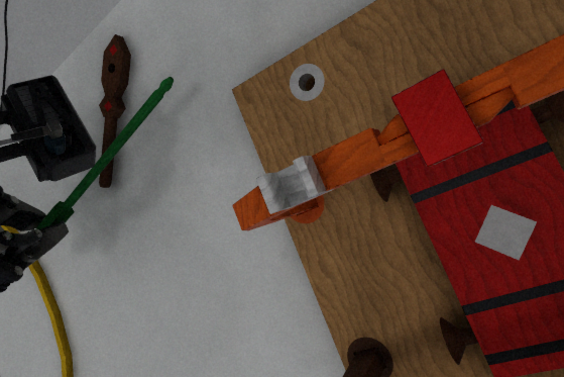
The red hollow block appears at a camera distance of 9.9 centimetres.
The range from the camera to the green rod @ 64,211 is 36.4 centimetres.
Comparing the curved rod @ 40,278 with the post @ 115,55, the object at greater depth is the curved rod.
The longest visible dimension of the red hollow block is 2.0 centimetres.
